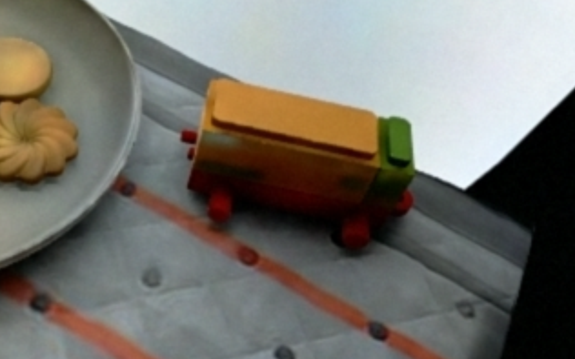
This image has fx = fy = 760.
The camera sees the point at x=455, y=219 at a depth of 15.2 inches.
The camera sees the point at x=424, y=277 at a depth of 14.1 inches.
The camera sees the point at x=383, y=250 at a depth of 14.2 inches.
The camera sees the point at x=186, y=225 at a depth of 13.4 inches.
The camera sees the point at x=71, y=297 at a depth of 12.0 inches.
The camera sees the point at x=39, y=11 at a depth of 15.2 inches.
